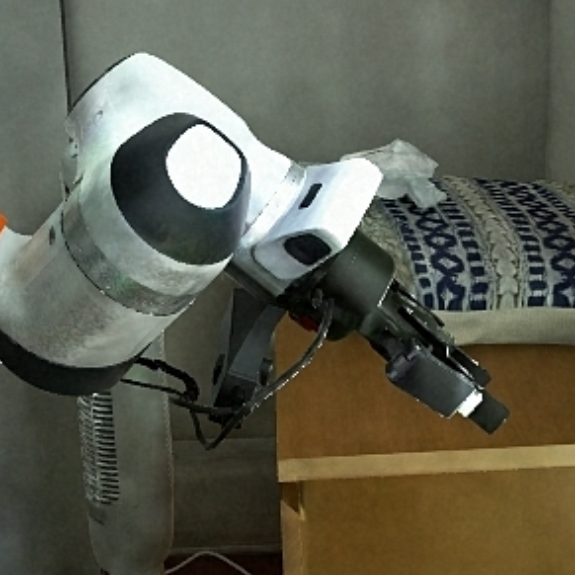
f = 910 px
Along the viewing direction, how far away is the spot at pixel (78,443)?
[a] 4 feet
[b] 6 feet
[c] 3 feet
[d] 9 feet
b
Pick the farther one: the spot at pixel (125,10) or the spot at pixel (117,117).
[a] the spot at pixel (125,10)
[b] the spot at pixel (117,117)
a
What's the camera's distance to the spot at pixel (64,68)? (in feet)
5 feet.
